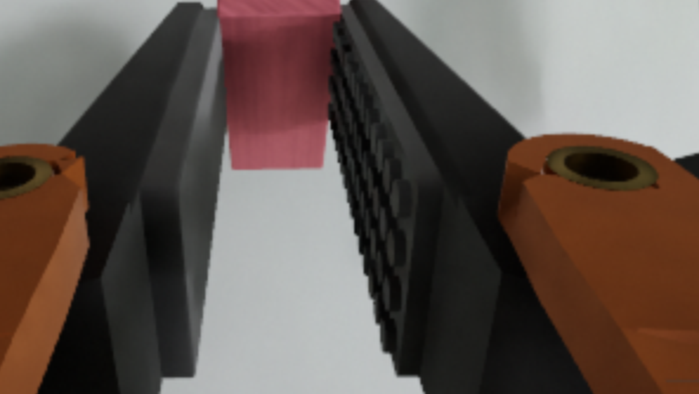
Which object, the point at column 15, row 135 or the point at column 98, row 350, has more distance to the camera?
point at column 15, row 135
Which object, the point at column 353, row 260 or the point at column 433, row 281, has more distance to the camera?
point at column 353, row 260
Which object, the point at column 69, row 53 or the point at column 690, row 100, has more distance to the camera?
point at column 690, row 100
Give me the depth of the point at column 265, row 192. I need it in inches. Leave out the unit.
6.9
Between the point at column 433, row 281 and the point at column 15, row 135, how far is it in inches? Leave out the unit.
4.0
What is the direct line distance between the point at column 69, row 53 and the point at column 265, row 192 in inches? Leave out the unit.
2.5
